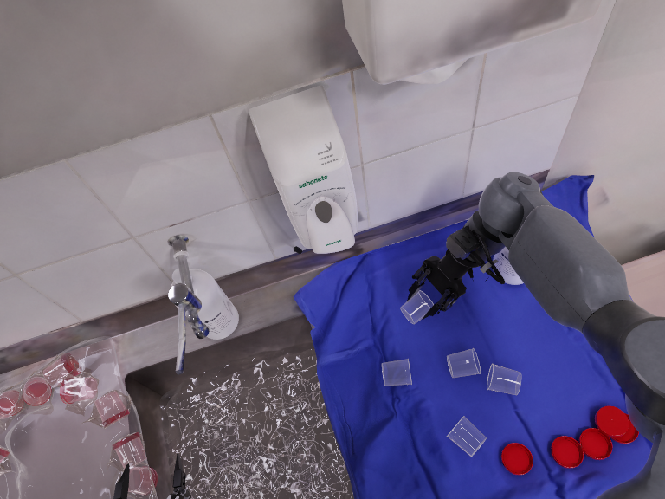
Seen from the camera, the spot at pixel <158, 394> lies at a depth of 121.9 cm.
Of the two, the white soap dispenser @ <290, 144> and the wrapped capped cups @ <54, 375>, the farther is the wrapped capped cups.
The spot at pixel <228, 73> appears at a camera distance of 65.6 cm.
A straight line from the chrome tap @ <187, 302> to the wrapped capped cups @ <54, 375> would be 43.9 cm long.
Judging by eye, the chrome tap @ <187, 302> is 80.3 cm from the camera.
In the real scene, the white soap dispenser @ <290, 144> and the spot at pixel <416, 72> are separated by 19.6 cm, point to point.
In the comparison between the spot at pixel <416, 72> and the spot at pixel <530, 289>, the closer to the camera is the spot at pixel <416, 72>.
In this image, the spot at pixel <628, 151> is behind the spot at pixel <337, 168> by roughly 44.1 cm.
